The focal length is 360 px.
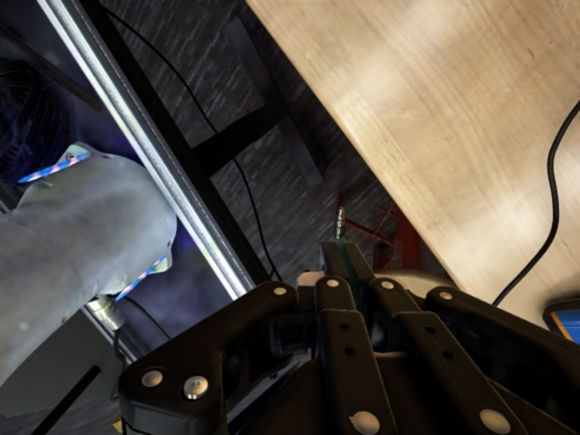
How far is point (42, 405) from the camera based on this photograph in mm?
794

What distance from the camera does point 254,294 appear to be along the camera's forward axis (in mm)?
111

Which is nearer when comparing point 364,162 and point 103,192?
point 103,192

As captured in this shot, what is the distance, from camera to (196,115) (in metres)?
1.313

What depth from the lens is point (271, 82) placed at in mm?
1082

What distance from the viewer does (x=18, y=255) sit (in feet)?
0.900

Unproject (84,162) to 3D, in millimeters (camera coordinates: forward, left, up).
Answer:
(391, 226, 60)

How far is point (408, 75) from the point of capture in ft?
0.733

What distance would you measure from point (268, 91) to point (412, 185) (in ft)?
3.052

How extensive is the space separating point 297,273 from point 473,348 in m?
1.417

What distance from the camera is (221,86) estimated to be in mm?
1241

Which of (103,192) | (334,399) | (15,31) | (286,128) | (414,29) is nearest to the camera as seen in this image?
(334,399)

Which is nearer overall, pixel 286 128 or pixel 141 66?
pixel 286 128

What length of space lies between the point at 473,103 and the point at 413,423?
206 mm

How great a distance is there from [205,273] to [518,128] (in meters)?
0.391

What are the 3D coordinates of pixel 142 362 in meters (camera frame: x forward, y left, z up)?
(0.081, 0.034, -0.033)

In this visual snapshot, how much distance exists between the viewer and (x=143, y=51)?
4.113 ft
